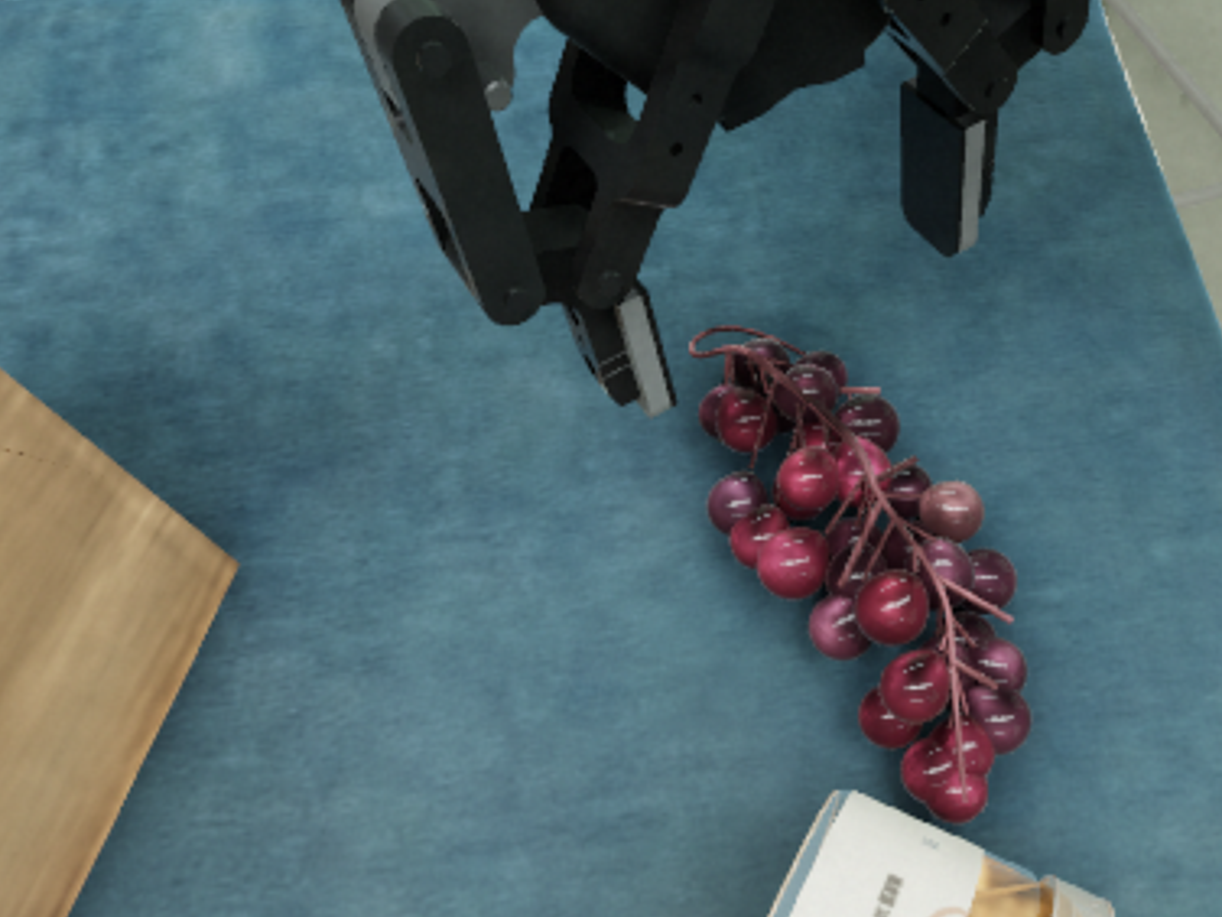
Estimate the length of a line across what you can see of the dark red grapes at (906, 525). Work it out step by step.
Actual size ≈ 5.3 cm
Endpoints: (806, 598), (965, 483)
Size in the image = √((965 − 806)² + (598 − 483)²) = 196 px
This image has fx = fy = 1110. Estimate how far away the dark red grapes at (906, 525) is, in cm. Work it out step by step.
Distance = focal length × actual size ÷ size in the image = 1110 × 5.3 ÷ 196 = 30.0 cm
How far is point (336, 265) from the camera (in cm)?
37.3
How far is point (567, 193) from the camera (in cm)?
21.8
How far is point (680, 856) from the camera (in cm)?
29.3
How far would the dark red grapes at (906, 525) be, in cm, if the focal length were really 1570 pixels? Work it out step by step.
Distance = focal length × actual size ÷ size in the image = 1570 × 5.3 ÷ 196 = 42.5 cm
